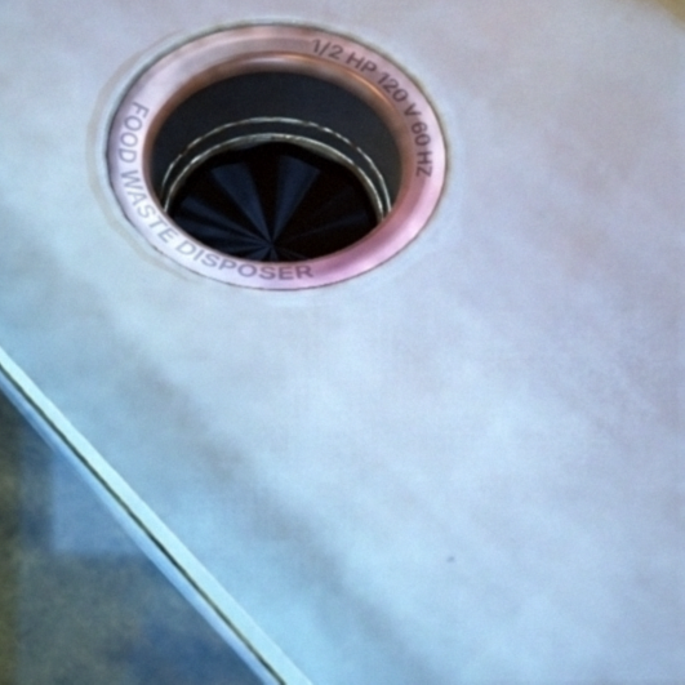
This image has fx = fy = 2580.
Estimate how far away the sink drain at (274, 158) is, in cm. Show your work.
Physical span ≈ 11.4 cm
Edge pixels: (106, 158), (444, 158)
Span in pixels = 444 - 106 = 338 px
Distance = focal length × physical span / span in pixels = 2580 × 11.4 / 338 = 87.0 cm
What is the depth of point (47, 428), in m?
0.54
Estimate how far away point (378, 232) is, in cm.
85.6
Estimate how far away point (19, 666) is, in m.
0.50
